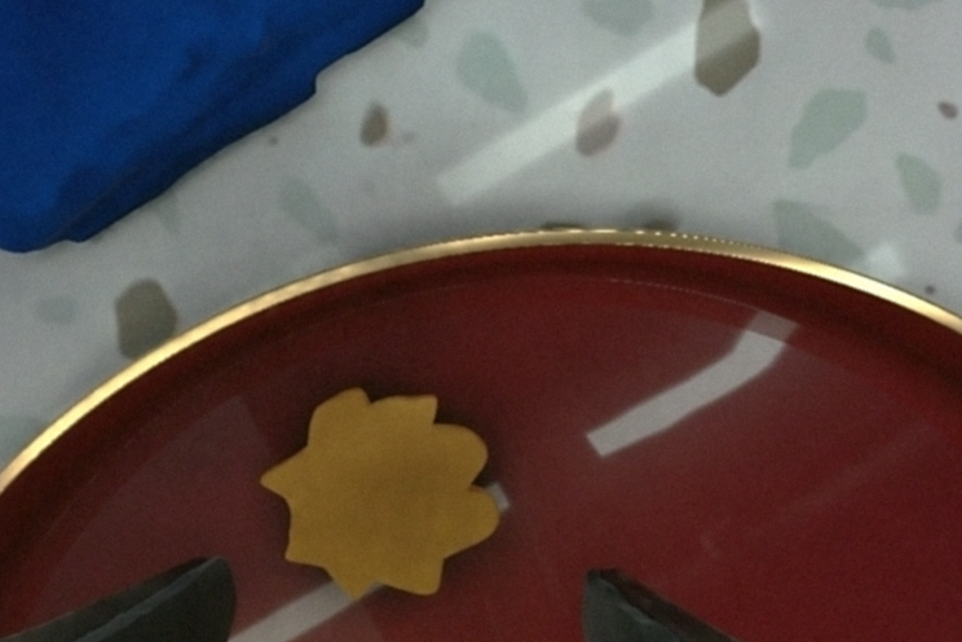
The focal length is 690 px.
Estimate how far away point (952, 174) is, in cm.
15.0
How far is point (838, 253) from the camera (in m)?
0.152
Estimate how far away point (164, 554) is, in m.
0.154
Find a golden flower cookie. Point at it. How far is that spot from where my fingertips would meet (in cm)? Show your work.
Where the fingertips would meet: at (401, 557), depth: about 10.9 cm
Golden flower cookie: at (343, 488), depth: about 13.8 cm
Forward = object depth - fingertip depth = 13.8 - 10.9 = 2.9 cm
Right of the fingertips: about -1.3 cm
Down from the fingertips: about -0.3 cm
Straight-line distance = sqrt(forward^2 + right^2 + down^2) = sqrt(2.9^2 + (-1.3)^2 + (-0.3)^2) = 3.2 cm
